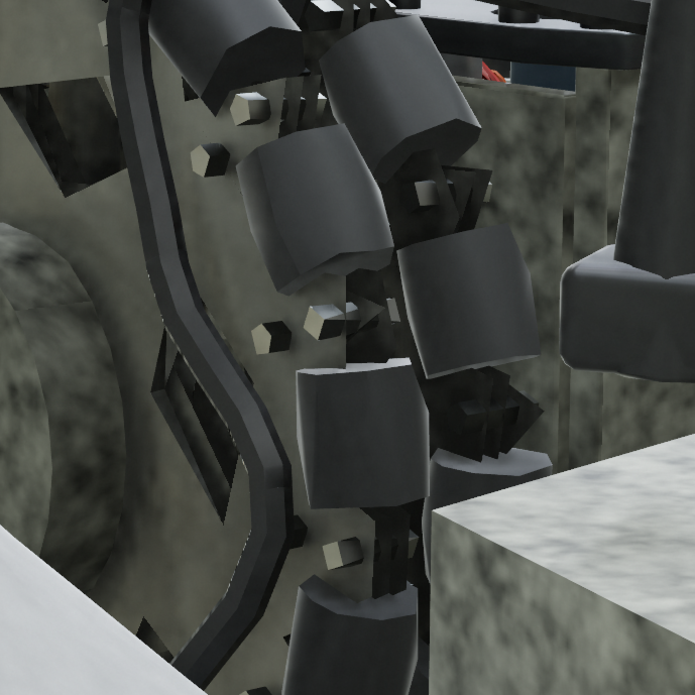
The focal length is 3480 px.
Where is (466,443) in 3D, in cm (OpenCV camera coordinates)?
(1.8, 1.5, 53.5)

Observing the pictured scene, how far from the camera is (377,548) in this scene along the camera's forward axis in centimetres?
52.0

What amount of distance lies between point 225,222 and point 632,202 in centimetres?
11.7

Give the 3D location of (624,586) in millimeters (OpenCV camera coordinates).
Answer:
(33, 29, 418)

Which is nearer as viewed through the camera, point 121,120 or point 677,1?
point 677,1

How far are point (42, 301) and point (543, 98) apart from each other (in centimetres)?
8.7

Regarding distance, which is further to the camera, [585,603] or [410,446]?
[410,446]

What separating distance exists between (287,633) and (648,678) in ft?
0.45

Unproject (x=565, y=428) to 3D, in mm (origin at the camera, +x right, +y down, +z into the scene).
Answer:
(36, 13, 569)

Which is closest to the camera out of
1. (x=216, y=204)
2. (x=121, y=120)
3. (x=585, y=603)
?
(x=585, y=603)

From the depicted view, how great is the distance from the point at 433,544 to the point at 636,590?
4.6 cm

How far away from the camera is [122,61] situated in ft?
1.65

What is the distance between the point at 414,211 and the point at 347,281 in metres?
0.02

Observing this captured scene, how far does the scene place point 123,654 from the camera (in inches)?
16.46

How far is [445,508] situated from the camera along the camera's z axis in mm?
457

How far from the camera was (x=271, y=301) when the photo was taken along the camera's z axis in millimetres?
528

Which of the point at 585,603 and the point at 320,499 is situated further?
the point at 320,499

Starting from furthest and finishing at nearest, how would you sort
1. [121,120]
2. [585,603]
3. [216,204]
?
[216,204] > [121,120] > [585,603]

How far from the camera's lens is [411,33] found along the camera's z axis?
540 mm

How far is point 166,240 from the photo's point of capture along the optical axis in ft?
1.63

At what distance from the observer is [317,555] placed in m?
0.53

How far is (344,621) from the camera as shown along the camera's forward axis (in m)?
0.52
